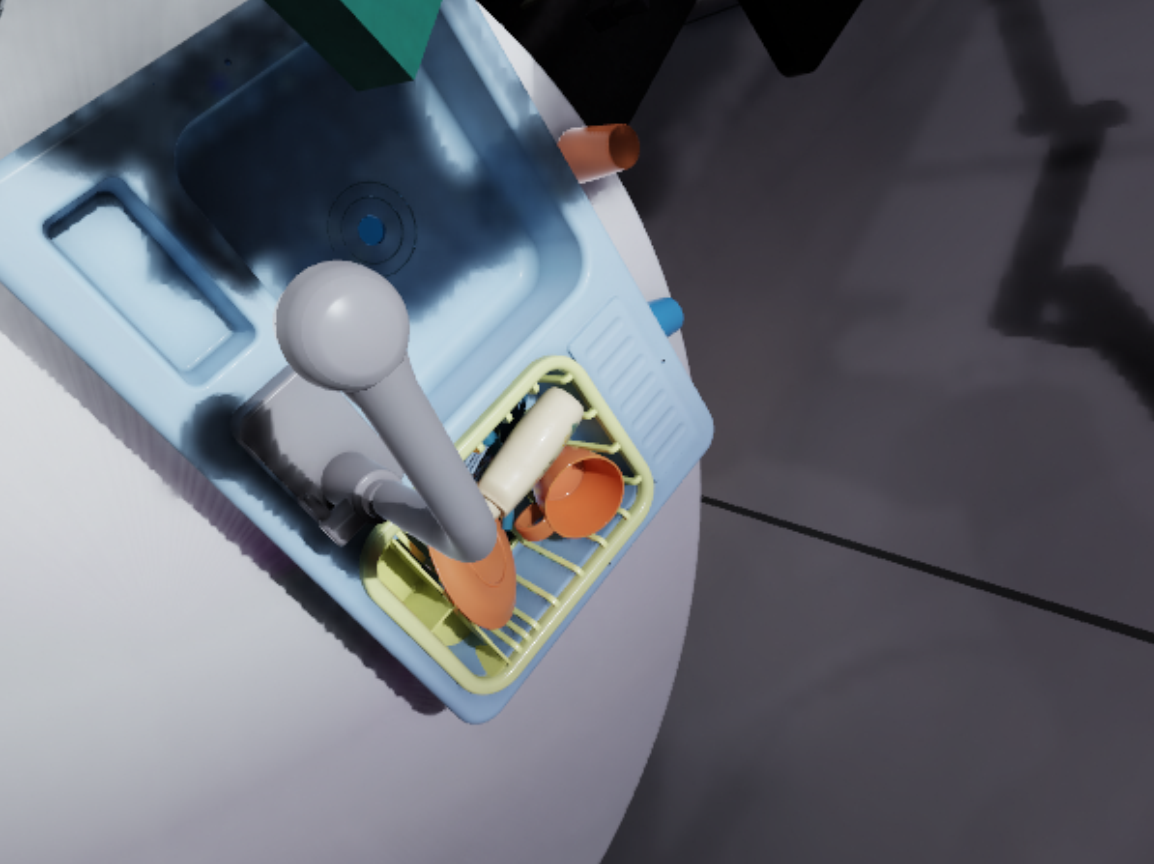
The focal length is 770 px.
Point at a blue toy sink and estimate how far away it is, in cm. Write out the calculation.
Pixel: (207, 296)
Opposite edges: (205, 476), (543, 121)
Span in pixels = sqrt((543 - 205)^2 + (476 - 121)^2) = 490 px
Actual span: about 26.4 cm
Distance from the camera = focal length * actual span / span in pixels = 770 * 26.4 / 490 = 41.5 cm
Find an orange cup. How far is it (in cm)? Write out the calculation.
Pixel: (592, 489)
Opposite edges: (543, 539), (608, 458)
Span in pixels = sqrt((608 - 543)^2 + (539 - 458)^2) = 104 px
Actual span: about 6.7 cm
Distance from the camera = focal length * actual span / span in pixels = 770 * 6.7 / 104 = 49.6 cm
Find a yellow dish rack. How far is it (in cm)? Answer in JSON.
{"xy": [401, 573], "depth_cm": 46.9}
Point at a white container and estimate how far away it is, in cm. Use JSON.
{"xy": [555, 418], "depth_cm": 45.3}
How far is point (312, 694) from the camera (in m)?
0.51
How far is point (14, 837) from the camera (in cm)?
41.8
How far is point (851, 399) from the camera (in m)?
1.11
